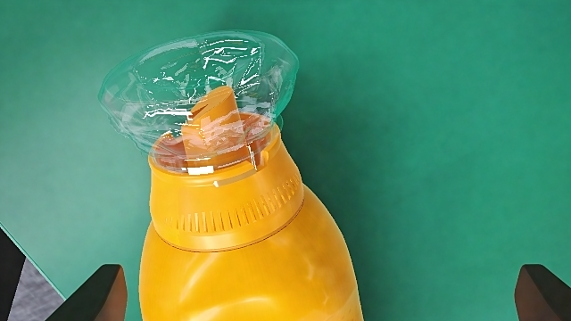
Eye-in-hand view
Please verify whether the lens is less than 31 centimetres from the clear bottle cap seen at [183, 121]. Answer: Yes
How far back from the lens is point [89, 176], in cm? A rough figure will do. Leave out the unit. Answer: 26
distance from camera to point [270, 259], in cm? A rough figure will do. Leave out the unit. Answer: 22
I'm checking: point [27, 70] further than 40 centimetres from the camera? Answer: No
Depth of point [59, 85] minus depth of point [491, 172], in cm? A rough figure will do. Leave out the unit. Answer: -5
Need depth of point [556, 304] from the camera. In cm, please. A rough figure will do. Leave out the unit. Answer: 13
